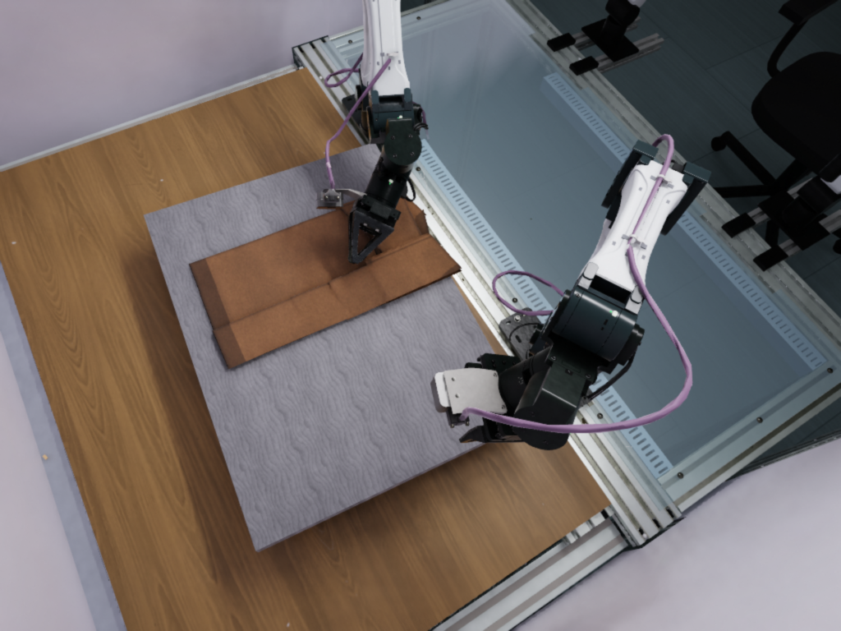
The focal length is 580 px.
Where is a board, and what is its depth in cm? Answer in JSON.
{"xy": [312, 433], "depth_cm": 85.7}
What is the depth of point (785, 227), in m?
1.19
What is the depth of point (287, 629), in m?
0.81
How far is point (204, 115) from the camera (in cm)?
122.6
